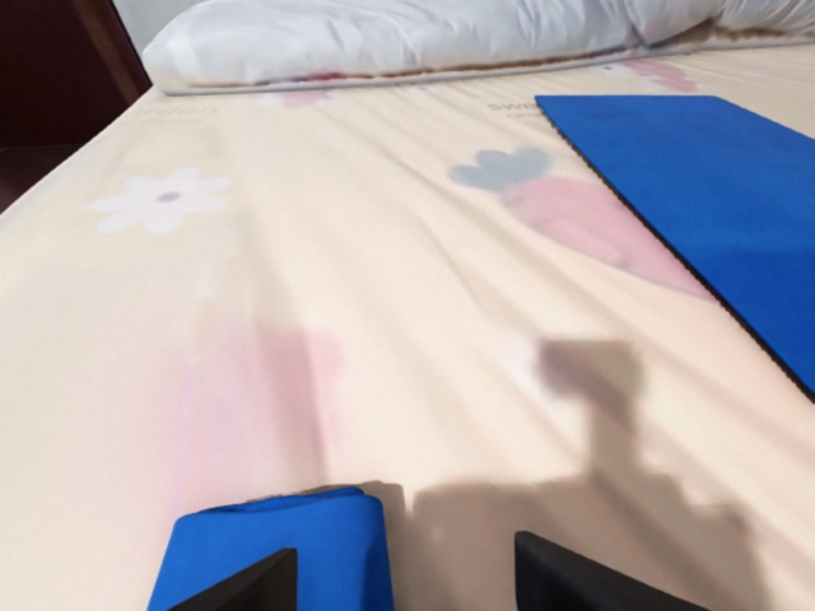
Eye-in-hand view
The camera's distance to the surface at column 609, row 248 comes out to 247 mm.
Measured left/right from the fingertips, the surface at column 376, row 278 sits 20 mm left.
The gap from the gripper tips to the surface at column 103, row 209 is around 330 mm.
With respect to the gripper tips, the lateral displacement of the surface at column 609, row 248 is 153 mm right.
